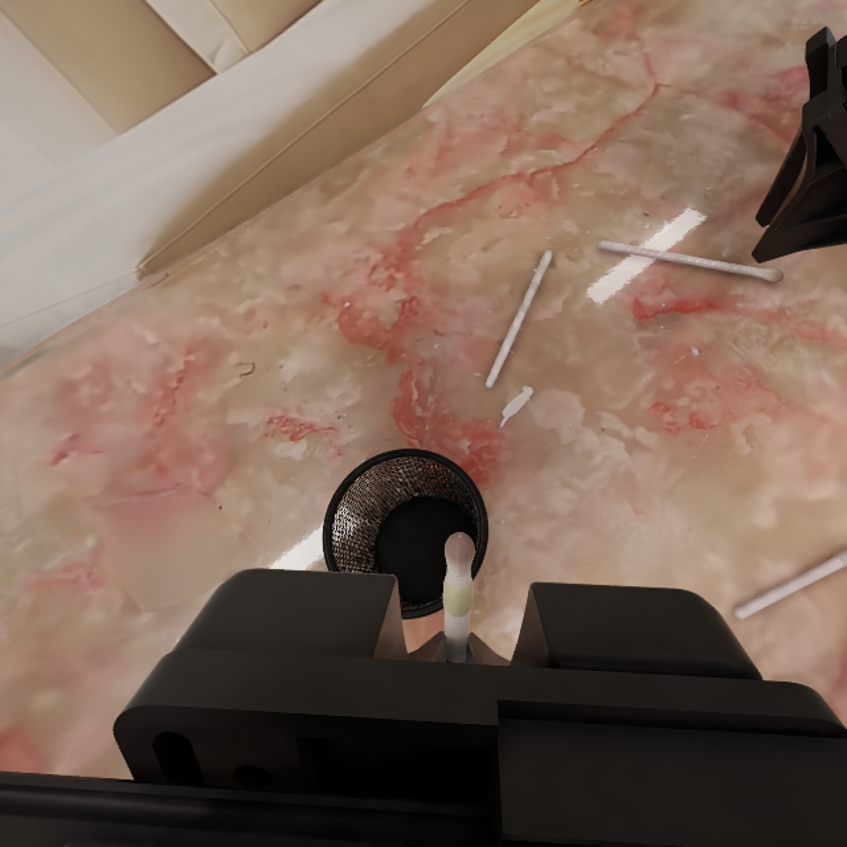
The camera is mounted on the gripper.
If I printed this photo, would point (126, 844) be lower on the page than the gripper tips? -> Yes.
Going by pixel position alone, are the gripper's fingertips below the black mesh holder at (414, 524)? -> Yes.
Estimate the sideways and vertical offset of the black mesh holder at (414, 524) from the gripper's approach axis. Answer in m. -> Left by 0.034 m / down by 0.066 m.
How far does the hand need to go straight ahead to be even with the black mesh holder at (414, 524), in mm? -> Roughly 153 mm.
